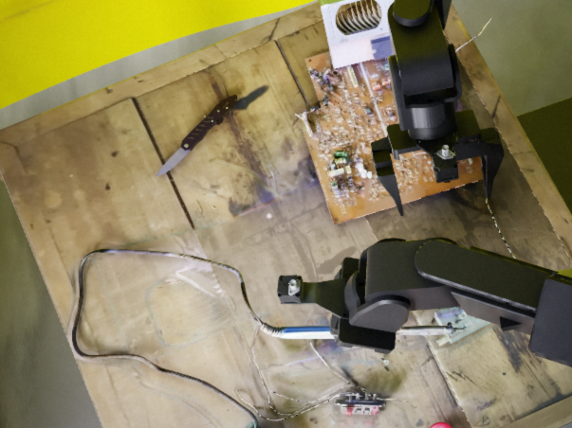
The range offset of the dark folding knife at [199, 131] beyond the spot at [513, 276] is 44 centimetres.
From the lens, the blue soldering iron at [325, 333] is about 214 centimetres away.
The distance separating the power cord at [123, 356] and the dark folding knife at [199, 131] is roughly 31 centimetres.
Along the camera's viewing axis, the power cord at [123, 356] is 221 centimetres out.
